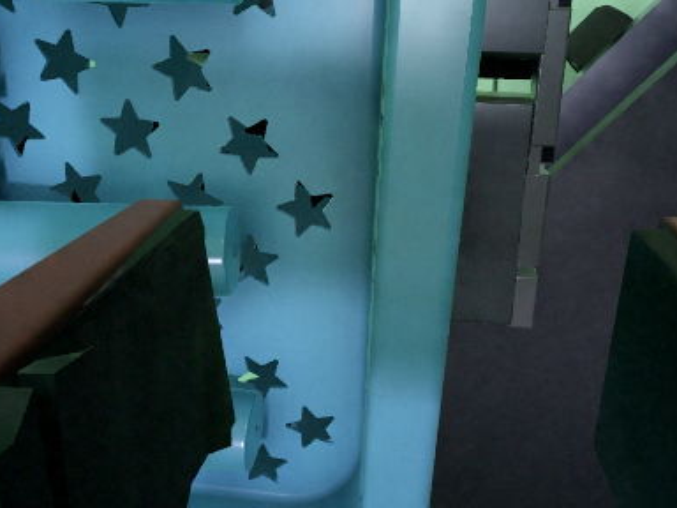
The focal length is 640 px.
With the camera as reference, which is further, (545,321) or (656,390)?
(545,321)

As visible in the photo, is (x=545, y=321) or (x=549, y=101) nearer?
(x=549, y=101)

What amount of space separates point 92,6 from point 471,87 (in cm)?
7.8

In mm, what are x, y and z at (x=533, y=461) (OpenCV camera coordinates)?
(94, 99, 302)

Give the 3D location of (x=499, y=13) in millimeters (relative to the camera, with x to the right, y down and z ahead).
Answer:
(33, -50, 130)

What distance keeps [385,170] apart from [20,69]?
0.082m

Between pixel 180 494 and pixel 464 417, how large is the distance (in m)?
0.256

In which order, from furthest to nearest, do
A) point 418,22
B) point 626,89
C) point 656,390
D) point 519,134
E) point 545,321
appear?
point 626,89
point 545,321
point 519,134
point 418,22
point 656,390

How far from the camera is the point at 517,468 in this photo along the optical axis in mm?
305

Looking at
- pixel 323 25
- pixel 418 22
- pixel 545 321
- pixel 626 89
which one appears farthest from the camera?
pixel 626 89

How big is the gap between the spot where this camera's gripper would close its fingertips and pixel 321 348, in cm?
8.0

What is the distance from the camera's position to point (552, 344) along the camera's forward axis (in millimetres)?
277

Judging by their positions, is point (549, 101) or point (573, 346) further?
point (573, 346)

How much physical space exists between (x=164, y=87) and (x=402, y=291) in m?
0.064

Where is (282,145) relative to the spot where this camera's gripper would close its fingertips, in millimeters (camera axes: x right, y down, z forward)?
(-18, -30, 61)

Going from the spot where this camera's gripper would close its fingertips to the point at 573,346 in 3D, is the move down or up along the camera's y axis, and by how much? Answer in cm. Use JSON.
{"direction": "down", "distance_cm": 3.2}

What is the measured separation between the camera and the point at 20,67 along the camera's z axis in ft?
0.423

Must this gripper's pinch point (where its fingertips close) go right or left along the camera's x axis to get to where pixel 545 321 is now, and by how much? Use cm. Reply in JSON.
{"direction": "right", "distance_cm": 8.2}

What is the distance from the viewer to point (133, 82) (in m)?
0.126

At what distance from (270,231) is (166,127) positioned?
1.14 inches

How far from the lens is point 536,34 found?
0.131 meters

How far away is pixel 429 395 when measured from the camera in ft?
0.339

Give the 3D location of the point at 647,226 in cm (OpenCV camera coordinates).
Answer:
(12.4, -1.1, 25.0)

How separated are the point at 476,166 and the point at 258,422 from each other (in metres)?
0.076

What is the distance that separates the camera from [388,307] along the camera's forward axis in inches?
3.86

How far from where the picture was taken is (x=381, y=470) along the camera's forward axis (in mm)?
110

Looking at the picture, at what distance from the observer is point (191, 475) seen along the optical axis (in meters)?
0.062
